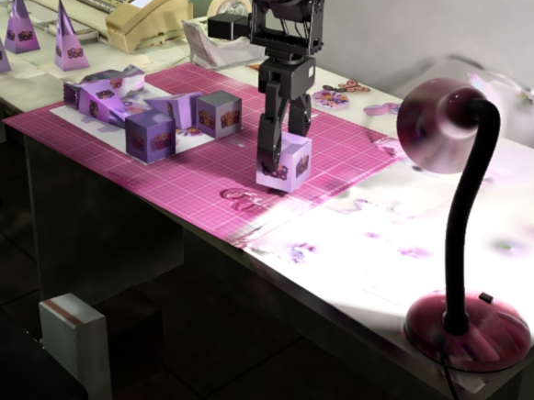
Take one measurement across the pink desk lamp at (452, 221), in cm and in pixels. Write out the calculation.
Physical size: about 33.1 cm
Endpoints: (432, 79), (474, 373)
Size in the image = sqrt((474 - 432)^2 + (373 - 79)^2) = 297 px
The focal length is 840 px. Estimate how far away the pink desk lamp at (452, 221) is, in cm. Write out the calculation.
Depth = focal length * physical size / size in the image = 840 * 33.1 / 297 = 93.6 cm
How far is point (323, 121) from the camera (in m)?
1.543
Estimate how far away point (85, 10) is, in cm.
201.7
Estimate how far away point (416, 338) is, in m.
0.959
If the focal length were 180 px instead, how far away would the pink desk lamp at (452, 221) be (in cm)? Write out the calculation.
Depth = focal length * physical size / size in the image = 180 * 33.1 / 297 = 20.1 cm
